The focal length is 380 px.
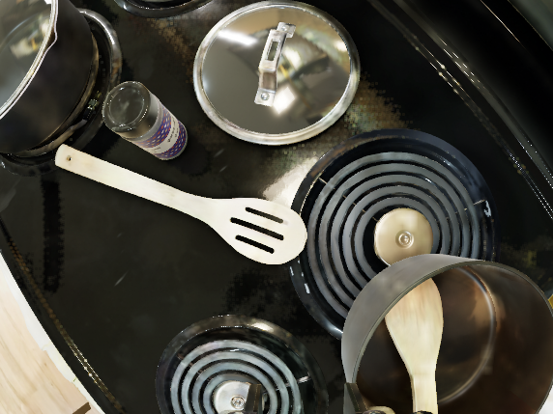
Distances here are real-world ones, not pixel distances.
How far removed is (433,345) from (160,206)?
29.9 centimetres

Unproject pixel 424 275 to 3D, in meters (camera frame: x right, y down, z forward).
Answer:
(0.101, 0.047, 0.241)

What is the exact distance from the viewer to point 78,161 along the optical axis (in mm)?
385

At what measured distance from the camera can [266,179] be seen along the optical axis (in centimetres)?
38.2

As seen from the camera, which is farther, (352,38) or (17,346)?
(17,346)

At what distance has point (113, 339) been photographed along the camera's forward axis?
0.38 metres

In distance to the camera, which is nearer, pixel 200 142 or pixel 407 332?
pixel 407 332

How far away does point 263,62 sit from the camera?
0.34 metres

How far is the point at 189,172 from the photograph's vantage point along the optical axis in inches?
15.25

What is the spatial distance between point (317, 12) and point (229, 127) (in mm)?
166

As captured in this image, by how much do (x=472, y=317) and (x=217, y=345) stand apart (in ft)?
0.86

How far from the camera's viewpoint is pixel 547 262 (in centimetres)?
35.4

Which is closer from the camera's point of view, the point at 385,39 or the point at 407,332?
the point at 407,332

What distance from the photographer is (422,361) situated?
0.923 ft

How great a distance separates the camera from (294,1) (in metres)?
0.39

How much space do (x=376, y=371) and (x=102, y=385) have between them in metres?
0.30

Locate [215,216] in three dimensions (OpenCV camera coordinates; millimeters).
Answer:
(-61, 10, 374)
